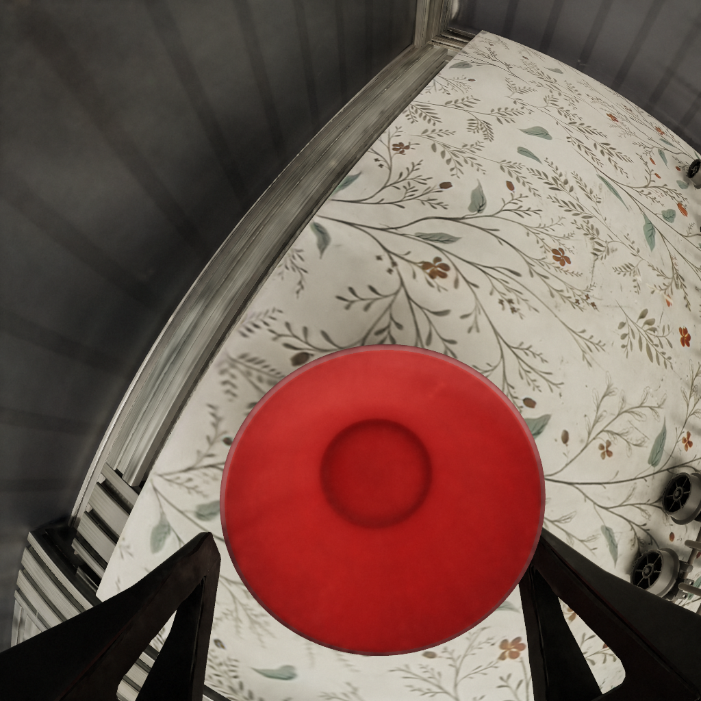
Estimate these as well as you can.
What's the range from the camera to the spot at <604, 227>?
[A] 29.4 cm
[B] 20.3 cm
B
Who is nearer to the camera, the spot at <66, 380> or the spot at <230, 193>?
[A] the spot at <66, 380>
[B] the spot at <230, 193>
A
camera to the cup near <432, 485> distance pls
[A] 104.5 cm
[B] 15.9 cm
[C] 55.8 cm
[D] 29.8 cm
B
